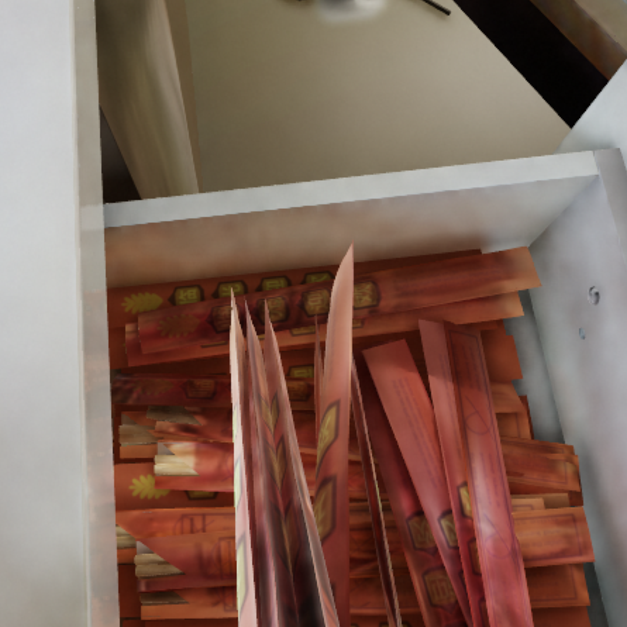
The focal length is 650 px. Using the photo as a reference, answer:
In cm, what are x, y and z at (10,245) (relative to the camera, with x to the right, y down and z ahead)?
(-11.1, -2.5, 22.6)

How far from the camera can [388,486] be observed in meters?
0.331

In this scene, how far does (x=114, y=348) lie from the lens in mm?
362

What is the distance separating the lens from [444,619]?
312 mm

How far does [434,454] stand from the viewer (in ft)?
1.098

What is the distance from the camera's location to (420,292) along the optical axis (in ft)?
1.223

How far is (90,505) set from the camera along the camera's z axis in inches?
8.12

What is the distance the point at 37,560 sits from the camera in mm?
196

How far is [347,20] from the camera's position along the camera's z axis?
1.306 m

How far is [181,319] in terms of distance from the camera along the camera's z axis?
357 millimetres

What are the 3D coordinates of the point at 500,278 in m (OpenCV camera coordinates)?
(0.100, -0.020, 0.379)

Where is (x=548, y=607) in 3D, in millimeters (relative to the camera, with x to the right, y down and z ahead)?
(114, 147, 344)
